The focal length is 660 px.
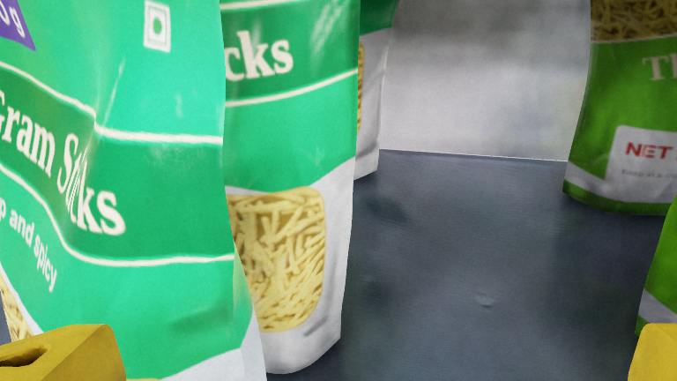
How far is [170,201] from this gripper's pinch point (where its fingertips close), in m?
0.092

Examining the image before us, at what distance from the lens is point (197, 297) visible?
0.192m

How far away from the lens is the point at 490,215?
0.495 m

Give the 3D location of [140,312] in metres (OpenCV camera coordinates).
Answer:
(-0.059, 0.036, 0.194)

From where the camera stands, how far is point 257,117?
28.5 centimetres

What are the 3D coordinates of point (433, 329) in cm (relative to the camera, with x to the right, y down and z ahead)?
(5.8, 8.5, 39.9)

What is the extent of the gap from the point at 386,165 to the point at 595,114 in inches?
6.82

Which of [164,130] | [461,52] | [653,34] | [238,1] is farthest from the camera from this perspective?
[461,52]

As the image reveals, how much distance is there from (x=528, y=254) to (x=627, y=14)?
0.559 feet

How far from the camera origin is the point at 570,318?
1.321 ft

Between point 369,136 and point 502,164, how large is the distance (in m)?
0.122

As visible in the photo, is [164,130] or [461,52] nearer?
[164,130]

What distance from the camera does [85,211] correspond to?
18.1 cm

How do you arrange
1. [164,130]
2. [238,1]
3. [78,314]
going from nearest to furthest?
1. [164,130]
2. [78,314]
3. [238,1]

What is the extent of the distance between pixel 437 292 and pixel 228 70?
0.221 meters

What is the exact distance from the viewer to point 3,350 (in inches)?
3.29

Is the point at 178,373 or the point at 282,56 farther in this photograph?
the point at 282,56

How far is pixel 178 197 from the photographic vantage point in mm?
170

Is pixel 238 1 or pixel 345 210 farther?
pixel 345 210

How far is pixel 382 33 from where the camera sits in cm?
47.7

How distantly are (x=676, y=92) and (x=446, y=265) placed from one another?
0.190 meters

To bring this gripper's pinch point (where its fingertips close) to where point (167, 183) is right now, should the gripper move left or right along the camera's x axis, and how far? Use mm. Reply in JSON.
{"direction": "left", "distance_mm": 49}

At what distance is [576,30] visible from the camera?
21.15 inches

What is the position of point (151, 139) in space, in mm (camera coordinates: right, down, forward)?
(-46, -13, 162)

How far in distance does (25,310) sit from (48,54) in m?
0.093

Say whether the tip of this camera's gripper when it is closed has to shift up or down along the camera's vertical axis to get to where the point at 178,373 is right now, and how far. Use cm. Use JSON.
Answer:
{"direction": "down", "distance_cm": 3.5}

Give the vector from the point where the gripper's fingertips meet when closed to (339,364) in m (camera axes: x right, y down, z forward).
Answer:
(-0.004, 0.077, 0.282)
